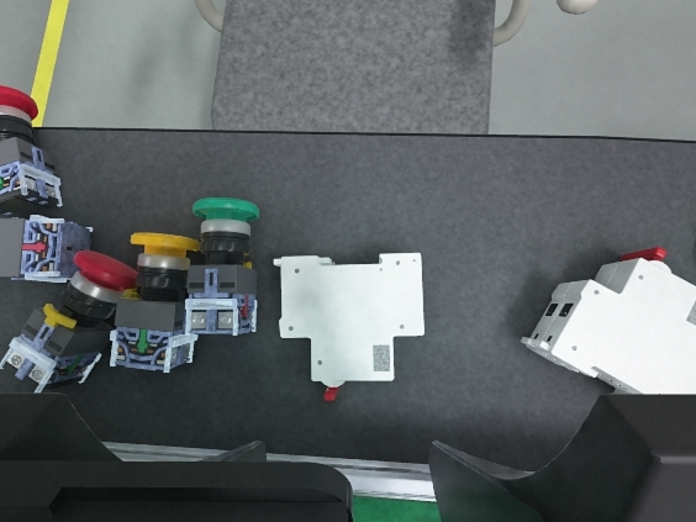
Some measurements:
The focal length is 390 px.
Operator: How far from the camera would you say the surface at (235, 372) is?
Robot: ~25.3 centimeters
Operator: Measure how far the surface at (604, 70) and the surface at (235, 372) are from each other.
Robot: ~120.7 centimeters
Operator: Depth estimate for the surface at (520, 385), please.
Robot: ~23.8 centimeters
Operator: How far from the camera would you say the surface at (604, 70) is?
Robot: ~101.5 centimeters
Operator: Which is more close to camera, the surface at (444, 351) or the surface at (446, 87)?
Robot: the surface at (444, 351)
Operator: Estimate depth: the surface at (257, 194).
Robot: ~26.6 centimeters
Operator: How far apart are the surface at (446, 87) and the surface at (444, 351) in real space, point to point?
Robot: ~43.9 centimeters
